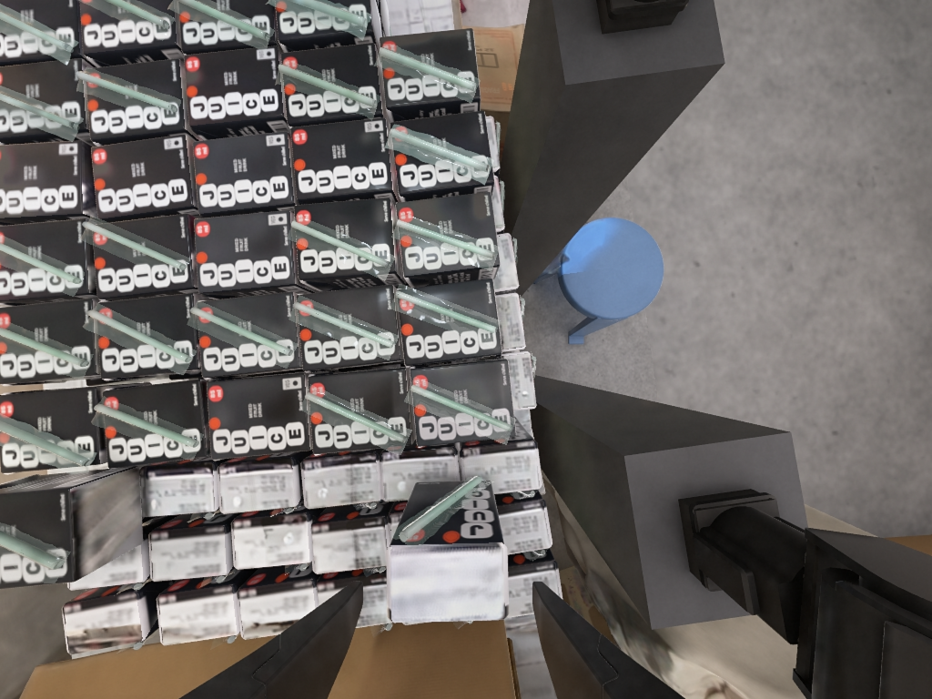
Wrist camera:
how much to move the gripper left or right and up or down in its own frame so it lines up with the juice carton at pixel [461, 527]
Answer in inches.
0.2 inches to the right / 0.8 inches up
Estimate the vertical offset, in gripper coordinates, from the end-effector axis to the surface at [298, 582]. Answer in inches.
1.8 inches down
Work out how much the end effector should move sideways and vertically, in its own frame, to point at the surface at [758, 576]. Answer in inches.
7.3 inches to the right / 1.5 inches down
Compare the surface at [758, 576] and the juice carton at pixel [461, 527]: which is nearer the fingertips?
The juice carton at pixel [461, 527]
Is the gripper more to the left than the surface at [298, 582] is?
No
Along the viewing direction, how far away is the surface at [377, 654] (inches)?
Around 8.8 inches
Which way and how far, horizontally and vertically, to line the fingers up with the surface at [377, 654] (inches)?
2.4 inches to the left / 5.7 inches down
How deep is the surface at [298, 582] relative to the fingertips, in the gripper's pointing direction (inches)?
Around 2.2 inches
